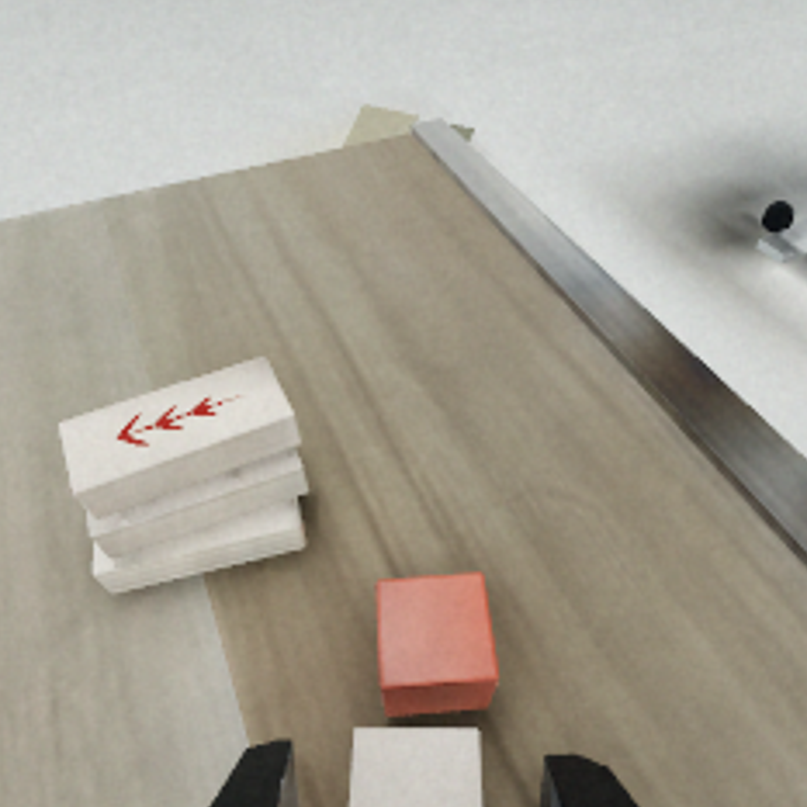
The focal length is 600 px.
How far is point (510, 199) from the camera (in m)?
0.306
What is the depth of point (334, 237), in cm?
29.5
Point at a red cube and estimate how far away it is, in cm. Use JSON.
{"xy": [438, 652], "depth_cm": 14.7}
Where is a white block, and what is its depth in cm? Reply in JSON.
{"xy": [167, 451], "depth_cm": 16.4}
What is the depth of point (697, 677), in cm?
17.2
